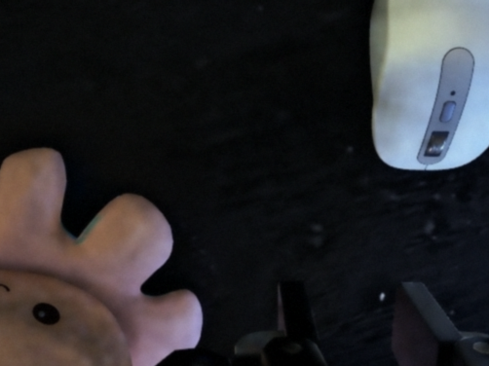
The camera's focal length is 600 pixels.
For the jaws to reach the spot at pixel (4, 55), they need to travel 13 cm to the left, 7 cm up and 13 cm forward.
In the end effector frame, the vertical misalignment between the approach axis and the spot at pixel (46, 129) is 3 cm up.
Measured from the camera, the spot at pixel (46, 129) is 29 cm away.
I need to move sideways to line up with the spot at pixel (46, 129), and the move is 12 cm to the left.
